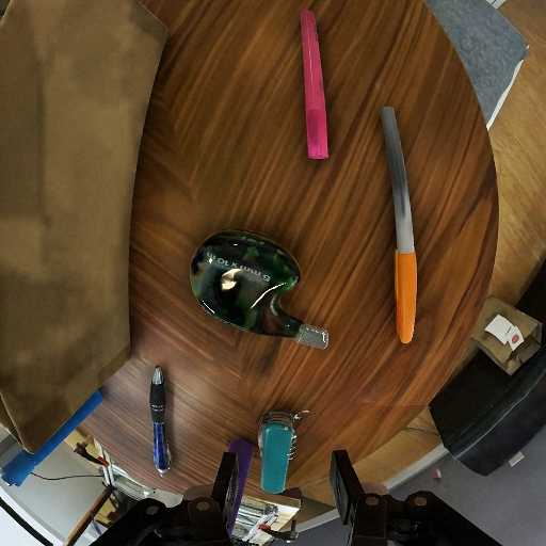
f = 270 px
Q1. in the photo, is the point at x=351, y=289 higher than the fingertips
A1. Yes.

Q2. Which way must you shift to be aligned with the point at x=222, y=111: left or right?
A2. Left.

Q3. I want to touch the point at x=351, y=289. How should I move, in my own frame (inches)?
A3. 1.4 inches to the right, 3.6 inches up and 0.8 inches forward.

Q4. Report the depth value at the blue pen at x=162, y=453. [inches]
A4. 7.2 inches.

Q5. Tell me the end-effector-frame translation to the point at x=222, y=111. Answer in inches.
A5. 1.3 inches to the left, 7.4 inches up and 0.2 inches forward.

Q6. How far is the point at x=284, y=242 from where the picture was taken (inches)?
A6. 5.6 inches.

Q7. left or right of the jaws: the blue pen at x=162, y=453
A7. Left.

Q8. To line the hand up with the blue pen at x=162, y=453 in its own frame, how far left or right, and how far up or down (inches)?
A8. 4.0 inches to the left and 2.0 inches down.

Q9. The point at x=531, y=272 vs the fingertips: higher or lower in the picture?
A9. Higher.

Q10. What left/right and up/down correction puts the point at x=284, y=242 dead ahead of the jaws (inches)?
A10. 0.0 inches to the left and 4.6 inches up.

